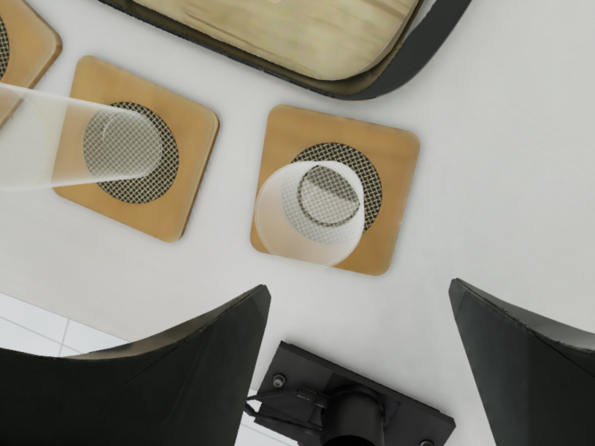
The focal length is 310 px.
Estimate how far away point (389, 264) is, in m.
0.315
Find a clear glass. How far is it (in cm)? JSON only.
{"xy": [306, 208], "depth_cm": 30.7}
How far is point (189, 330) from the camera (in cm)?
9.1
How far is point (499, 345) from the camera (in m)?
0.097
